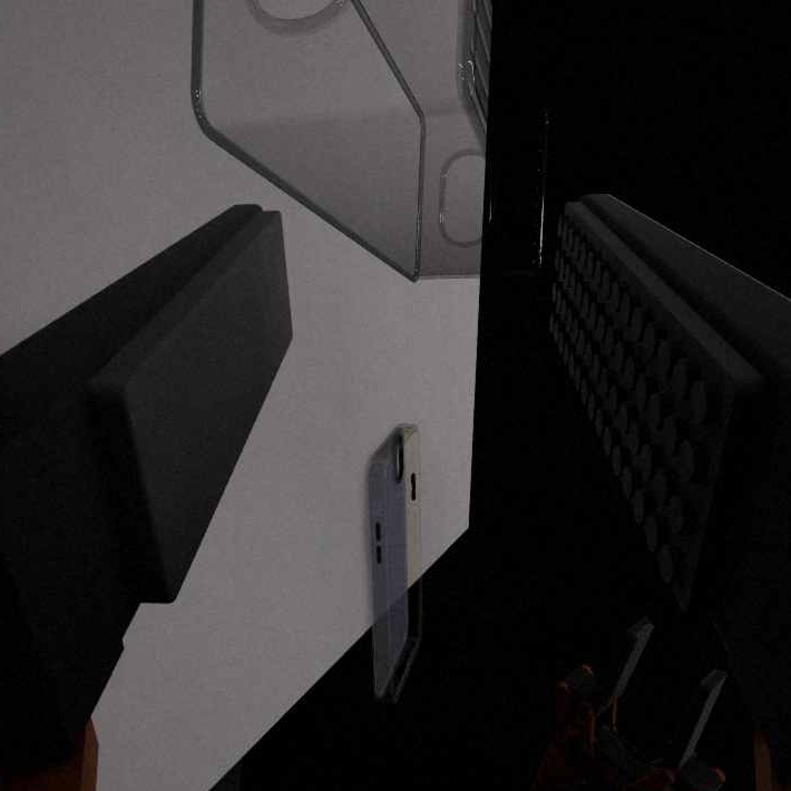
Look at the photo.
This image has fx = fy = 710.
- Quick check: fingertips to the clear plastic tray at <419, 91>, along the approach axis, how far?
- It's 83 millimetres.
- If the gripper moves 100 millimetres in the direction it points, is it still short of the translucent lavender phone case at <402, 560>, or not? Write 1 for yes and 0 for no.
- 1
- on the wrist cam picture how far up or down is the translucent lavender phone case at <402, 560> from where the fingers aim
- Moving 245 millimetres down aligns it.
- By how much should the gripper move forward to bring its tips level with the surface at <377, 548>?
- About 182 millimetres along the axis.
- What does the arm have to do, in the gripper's frame, to bring its fingertips to the surface at <568, 701>?
- You'd move 111 millimetres to the right, 353 millimetres down and 230 millimetres forward.
- What lateral offset separates the surface at <377, 548> from the gripper's fingertips?
- For the surface at <377, 548>: 15 millimetres to the left.
